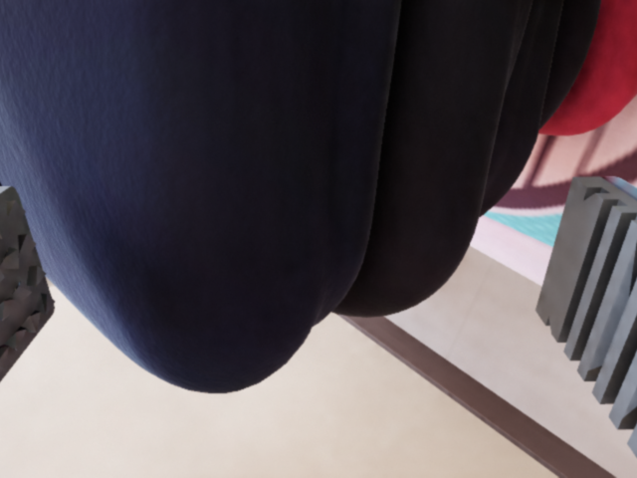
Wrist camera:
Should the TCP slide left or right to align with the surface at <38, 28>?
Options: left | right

left

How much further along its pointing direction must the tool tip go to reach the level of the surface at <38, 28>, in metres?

0.008 metres

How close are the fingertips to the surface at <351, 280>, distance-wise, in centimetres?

1.8 centimetres

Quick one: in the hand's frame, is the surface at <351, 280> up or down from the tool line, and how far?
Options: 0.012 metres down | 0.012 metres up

0.012 metres down

